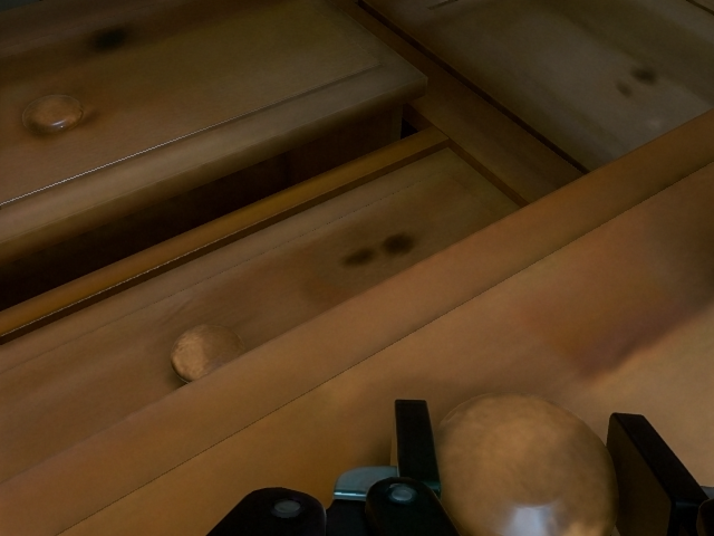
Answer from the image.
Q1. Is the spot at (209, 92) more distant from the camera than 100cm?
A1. no

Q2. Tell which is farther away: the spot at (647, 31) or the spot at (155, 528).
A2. the spot at (647, 31)

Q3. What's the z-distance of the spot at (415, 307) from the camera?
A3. 21.9cm

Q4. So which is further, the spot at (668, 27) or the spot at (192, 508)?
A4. the spot at (668, 27)

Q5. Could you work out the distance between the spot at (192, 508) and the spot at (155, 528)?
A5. 0.9cm

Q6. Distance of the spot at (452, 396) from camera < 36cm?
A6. yes

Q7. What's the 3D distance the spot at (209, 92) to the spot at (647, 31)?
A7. 44.3cm

